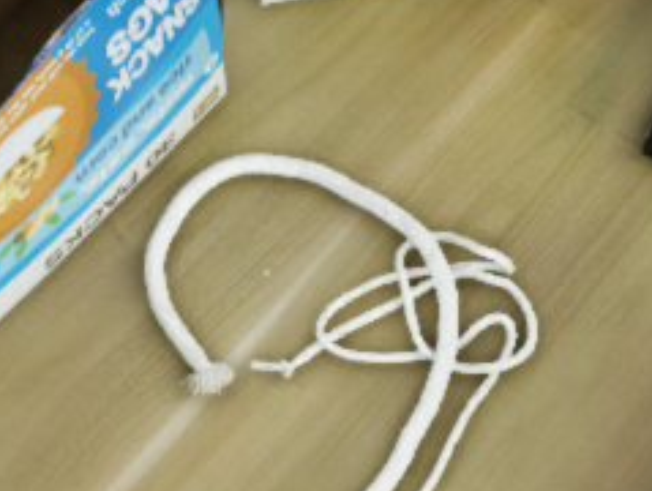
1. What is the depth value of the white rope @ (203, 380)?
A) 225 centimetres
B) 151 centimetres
B) 151 centimetres
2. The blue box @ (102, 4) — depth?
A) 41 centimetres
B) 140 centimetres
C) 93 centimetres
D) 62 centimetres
B) 140 centimetres
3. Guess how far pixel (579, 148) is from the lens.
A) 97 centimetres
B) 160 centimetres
B) 160 centimetres
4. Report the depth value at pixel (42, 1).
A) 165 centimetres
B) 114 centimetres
A) 165 centimetres
